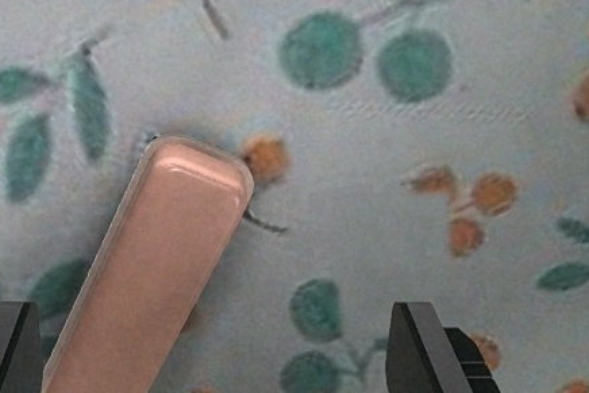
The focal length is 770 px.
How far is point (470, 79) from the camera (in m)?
0.315
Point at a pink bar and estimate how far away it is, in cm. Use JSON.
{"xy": [137, 335], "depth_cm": 33.5}
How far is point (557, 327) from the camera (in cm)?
36.7
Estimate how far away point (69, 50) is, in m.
0.308
